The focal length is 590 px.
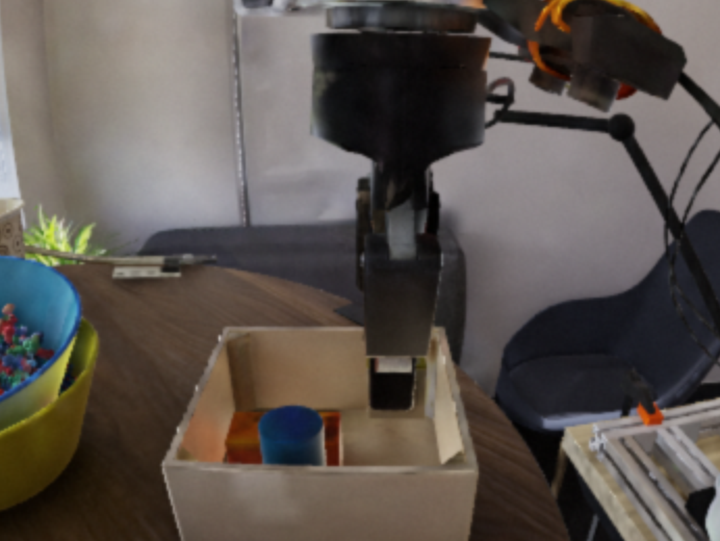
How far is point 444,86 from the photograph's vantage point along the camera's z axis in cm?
21.3

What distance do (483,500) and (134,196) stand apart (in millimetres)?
1609

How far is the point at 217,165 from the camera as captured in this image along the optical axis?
1.651 metres

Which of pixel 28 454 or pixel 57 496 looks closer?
pixel 28 454

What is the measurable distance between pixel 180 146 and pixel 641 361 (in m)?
1.542

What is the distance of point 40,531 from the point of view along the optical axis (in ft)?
0.859

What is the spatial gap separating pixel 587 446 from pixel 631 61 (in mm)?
642

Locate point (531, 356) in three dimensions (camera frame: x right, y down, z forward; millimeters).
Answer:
(523, 262, 1741)

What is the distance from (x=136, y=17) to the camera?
1482mm

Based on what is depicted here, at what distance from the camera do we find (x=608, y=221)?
67.70 inches

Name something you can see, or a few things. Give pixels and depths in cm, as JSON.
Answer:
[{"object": "yellow bowl", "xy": [26, 452], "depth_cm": 25.4}]

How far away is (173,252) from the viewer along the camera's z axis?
1.573 meters

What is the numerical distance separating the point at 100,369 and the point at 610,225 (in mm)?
1643

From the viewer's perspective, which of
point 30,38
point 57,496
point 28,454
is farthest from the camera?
point 30,38

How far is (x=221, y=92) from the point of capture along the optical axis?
5.160 ft

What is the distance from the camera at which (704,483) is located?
0.568 metres

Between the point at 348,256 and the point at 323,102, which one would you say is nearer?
the point at 323,102

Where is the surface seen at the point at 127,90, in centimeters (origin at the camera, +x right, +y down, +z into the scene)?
(-66.4, -51.8, 156.0)
